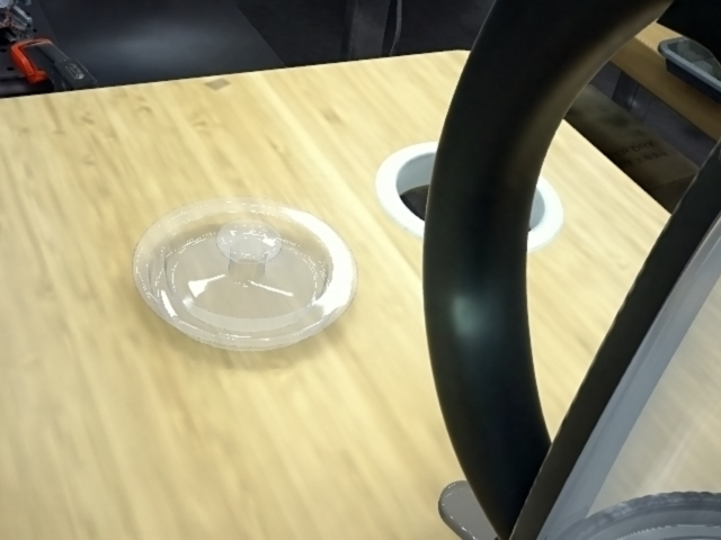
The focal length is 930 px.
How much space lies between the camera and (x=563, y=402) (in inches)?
14.33

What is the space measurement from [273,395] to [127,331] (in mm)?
64

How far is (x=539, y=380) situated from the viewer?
0.371 m

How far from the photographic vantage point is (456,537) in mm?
309

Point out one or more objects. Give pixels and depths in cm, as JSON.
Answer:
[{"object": "clear lid", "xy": [217, 252], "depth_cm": 39.3}]

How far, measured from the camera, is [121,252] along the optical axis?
394mm

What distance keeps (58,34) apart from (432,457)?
489 millimetres

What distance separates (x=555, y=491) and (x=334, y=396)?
0.125 m

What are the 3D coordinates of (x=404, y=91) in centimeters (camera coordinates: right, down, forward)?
(2.6, -10.3, 53.7)

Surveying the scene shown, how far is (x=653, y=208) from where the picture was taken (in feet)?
1.575

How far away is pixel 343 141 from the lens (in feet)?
1.596

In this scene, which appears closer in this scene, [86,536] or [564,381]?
[86,536]

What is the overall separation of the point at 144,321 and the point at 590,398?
0.201 metres

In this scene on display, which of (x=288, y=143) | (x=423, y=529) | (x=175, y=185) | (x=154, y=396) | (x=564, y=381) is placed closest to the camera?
(x=423, y=529)

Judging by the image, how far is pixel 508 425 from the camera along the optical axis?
257 millimetres

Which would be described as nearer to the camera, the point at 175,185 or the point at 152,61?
the point at 175,185

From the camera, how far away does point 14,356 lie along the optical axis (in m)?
0.341

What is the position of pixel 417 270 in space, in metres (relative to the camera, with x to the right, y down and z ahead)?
(0.025, 0.000, 0.413)
